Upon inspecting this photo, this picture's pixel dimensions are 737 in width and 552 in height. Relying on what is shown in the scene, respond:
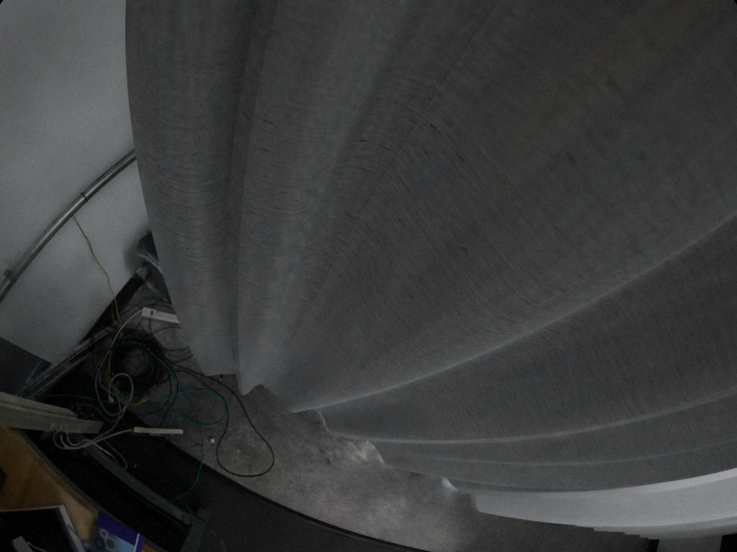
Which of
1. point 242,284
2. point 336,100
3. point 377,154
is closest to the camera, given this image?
point 336,100

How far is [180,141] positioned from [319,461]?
5.485 feet

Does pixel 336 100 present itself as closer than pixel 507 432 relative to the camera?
Yes

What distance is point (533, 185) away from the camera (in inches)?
6.51

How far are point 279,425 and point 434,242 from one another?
1555mm

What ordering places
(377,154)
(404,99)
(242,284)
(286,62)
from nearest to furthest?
(286,62) < (404,99) < (377,154) < (242,284)

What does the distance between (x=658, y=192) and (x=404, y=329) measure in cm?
27.6

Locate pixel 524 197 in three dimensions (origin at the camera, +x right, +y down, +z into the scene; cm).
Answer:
(9.6, -4.9, 17.4)

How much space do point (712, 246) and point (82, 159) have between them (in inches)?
54.68

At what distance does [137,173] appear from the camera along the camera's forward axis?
100.8 centimetres

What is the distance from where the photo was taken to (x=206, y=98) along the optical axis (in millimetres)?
169

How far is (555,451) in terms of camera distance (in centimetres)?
56.6

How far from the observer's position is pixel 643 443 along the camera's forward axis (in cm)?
37.7

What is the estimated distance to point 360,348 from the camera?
1.479ft

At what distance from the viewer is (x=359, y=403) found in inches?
39.58

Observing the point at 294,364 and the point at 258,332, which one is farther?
the point at 294,364

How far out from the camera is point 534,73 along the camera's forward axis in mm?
133

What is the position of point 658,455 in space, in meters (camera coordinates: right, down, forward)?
(0.577, 0.357, 0.363)

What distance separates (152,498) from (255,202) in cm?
144.4

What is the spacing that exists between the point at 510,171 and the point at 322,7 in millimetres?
140

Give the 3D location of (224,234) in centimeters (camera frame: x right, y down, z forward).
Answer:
(-16.6, -4.8, 33.5)

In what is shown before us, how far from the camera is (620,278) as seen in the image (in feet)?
0.578

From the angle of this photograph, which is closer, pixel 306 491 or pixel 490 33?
pixel 490 33
